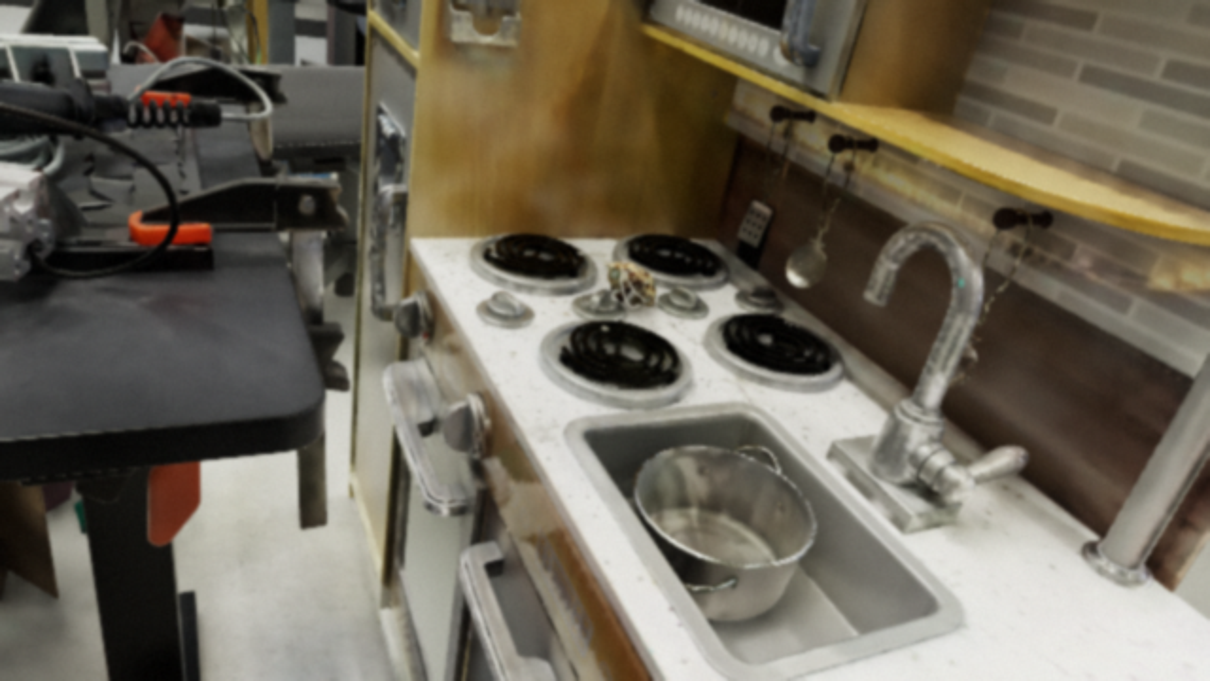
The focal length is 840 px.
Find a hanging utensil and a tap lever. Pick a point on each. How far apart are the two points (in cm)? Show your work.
Hanging utensil: at (793, 261), depth ~ 82.6 cm
Tap lever: at (931, 473), depth ~ 57.6 cm
Gap across the image ~ 17.3 cm
Depth gap = 82.6 - 57.6 = 25.0 cm
Total distance = sqrt(gap across the image**2 + depth gap**2) = sqrt(17.3**2 + 25.0**2) = 30.4 cm
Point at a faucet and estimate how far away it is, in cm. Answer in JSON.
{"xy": [940, 369], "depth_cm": 57.1}
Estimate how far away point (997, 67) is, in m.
0.651
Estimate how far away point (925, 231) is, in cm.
58.2
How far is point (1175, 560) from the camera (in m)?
0.574
